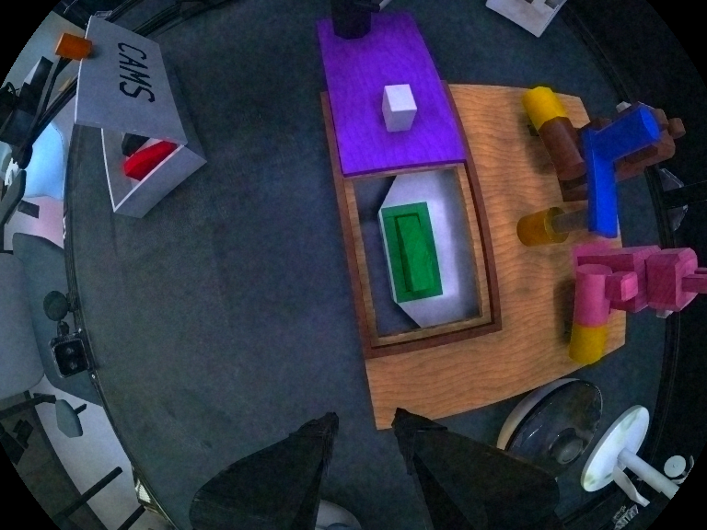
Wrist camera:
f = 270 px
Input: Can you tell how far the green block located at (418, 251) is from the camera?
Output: The camera is 0.163 meters from the green block located at (418, 251).
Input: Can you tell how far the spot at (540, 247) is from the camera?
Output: The camera is 0.147 meters from the spot at (540, 247).
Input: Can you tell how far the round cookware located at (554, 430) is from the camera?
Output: The camera is 0.147 meters from the round cookware located at (554, 430).
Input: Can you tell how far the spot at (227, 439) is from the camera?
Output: The camera is 0.200 meters from the spot at (227, 439).
